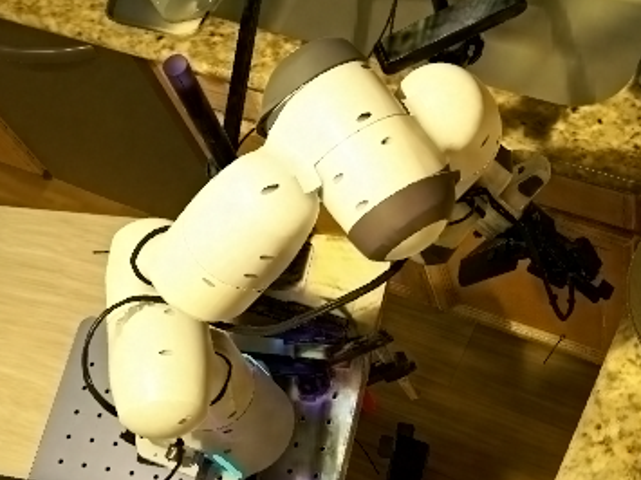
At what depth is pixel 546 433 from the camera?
228.2cm

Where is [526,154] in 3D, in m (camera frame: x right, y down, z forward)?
(0.291, -0.120, 1.558)

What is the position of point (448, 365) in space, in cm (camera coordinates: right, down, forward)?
(28.5, 27.9, 241.0)

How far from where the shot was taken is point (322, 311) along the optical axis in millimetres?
1026

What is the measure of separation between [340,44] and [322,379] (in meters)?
0.63

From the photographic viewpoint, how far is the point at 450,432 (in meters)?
2.33

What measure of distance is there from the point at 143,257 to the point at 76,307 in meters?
0.62

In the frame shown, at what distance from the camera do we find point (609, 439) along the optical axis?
4.377 ft

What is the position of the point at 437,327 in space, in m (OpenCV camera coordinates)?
(0.265, 0.198, 2.459)

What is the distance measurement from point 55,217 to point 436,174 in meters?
0.97

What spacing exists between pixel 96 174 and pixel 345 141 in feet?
5.55

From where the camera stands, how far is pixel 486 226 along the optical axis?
146.2 cm

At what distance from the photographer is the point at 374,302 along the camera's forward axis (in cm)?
158.3

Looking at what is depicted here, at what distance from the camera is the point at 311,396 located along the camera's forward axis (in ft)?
4.94

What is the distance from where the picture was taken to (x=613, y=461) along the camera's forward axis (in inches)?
51.98

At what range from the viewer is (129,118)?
2185 millimetres
